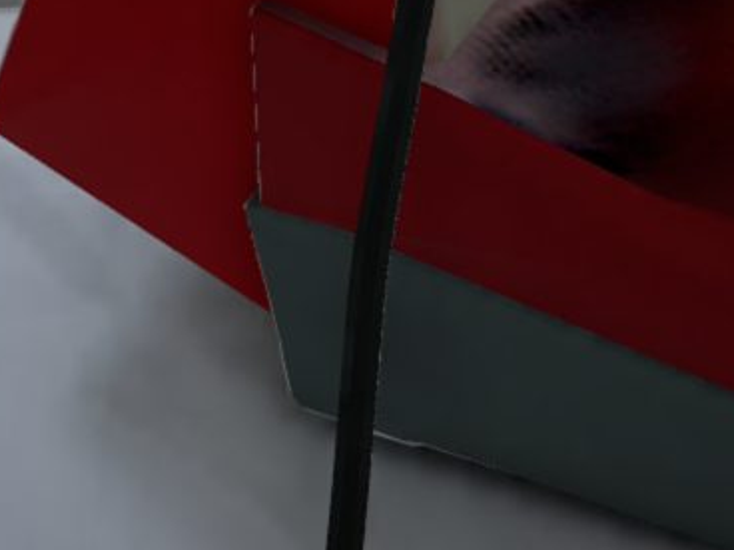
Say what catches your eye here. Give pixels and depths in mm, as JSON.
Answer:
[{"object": "black iron cord", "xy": [364, 293], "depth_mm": 510}]

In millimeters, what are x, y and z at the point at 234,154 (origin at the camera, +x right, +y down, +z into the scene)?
(-24, -22, 637)

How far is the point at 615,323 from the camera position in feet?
2.00

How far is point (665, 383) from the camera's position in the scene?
2.007 feet

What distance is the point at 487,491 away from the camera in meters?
0.65

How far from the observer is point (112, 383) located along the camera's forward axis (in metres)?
0.68

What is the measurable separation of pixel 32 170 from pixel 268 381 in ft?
0.28

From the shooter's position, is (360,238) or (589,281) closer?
(360,238)

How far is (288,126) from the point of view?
2.031ft

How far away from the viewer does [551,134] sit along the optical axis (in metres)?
0.59

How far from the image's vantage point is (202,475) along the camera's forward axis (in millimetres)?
655

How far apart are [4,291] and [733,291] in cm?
17.3

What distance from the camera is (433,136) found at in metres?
0.60

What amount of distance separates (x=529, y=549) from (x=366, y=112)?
0.09 metres

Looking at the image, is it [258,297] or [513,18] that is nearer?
[513,18]

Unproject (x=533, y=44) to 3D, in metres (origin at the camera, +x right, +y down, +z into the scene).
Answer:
(0.029, -0.041, 0.610)

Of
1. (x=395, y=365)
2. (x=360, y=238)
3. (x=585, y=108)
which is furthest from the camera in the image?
(x=395, y=365)

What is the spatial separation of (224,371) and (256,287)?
28 mm
